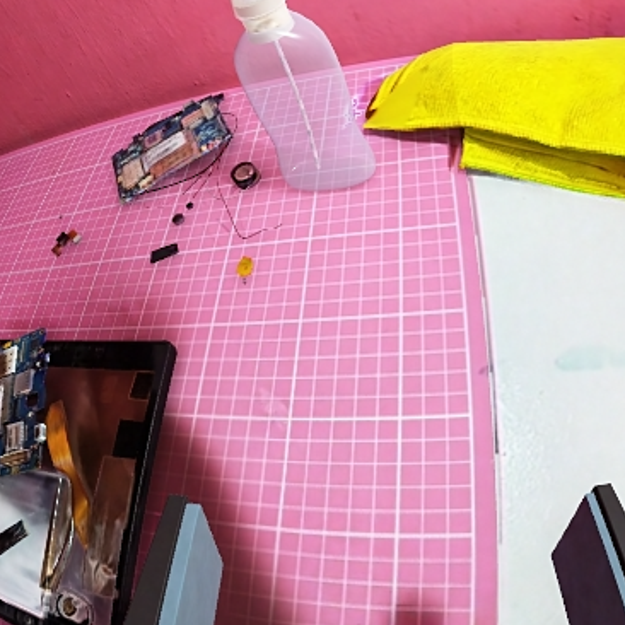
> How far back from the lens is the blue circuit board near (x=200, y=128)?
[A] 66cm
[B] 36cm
B
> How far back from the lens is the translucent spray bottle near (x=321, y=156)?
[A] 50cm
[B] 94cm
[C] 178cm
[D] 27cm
D
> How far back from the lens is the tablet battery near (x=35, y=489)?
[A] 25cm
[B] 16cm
A
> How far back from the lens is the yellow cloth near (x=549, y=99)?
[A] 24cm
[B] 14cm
A
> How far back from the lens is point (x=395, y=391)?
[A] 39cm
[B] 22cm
B
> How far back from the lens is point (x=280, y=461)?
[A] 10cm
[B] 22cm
B
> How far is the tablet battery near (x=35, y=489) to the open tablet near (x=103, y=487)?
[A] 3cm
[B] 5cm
B
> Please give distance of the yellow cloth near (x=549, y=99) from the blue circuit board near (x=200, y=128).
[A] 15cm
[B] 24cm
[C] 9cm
B
